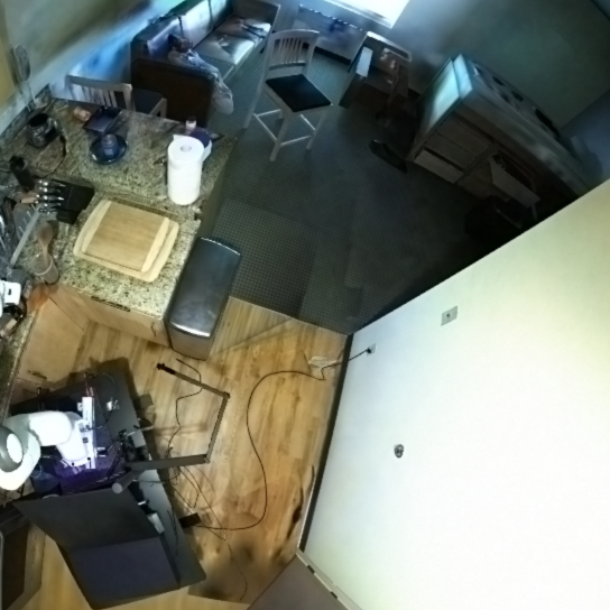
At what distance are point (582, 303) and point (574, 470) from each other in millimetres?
464

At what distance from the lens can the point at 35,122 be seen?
1.18 metres

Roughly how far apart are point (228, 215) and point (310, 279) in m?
0.80

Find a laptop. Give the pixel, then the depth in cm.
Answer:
[107, 548], 94.8 cm

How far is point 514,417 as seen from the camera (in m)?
0.89

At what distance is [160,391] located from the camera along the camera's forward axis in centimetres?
200.7

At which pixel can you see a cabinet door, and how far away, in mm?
[59,338], 1535 mm

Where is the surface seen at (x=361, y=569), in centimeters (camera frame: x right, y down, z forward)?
(25.8, 119.3, 123.6)

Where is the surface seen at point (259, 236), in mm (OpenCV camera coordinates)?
(-344, -525, 2586)

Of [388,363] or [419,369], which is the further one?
[388,363]

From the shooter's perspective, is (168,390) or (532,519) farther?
(168,390)

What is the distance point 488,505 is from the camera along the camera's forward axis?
2.706ft

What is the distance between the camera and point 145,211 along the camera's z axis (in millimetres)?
1430

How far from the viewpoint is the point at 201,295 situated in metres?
1.63

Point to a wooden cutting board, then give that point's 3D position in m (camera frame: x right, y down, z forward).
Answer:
(77, 251), at (-0.996, -0.248, 1.289)

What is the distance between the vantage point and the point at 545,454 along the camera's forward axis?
0.72 meters

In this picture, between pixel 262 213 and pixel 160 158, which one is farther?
pixel 262 213

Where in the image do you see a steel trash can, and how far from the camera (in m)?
(203, 269), 1.679 m

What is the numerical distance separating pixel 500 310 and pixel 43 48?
2.46m

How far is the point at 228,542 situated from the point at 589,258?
234.2cm

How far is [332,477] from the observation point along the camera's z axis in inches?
75.20
